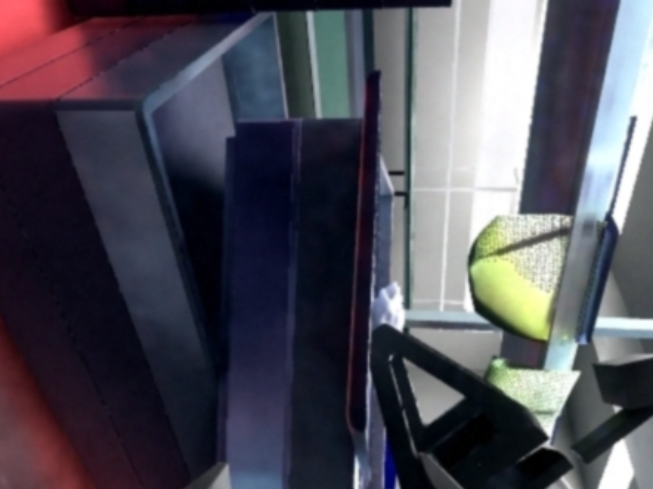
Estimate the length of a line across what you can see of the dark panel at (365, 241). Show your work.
Actual span ≈ 16.8 cm
Edges: (358, 462), (372, 71)
Span in the image = √((372 - 358)² + (462 - 71)²) = 391 px
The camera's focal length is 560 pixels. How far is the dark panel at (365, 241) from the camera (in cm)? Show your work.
Depth = focal length × actual span / span in the image = 560 × 16.8 / 391 = 24.1 cm
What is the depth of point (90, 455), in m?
0.368
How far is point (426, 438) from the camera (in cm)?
34.5
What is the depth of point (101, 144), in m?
0.229
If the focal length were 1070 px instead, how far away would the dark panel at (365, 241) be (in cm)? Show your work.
Depth = focal length × actual span / span in the image = 1070 × 16.8 / 391 = 46.0 cm
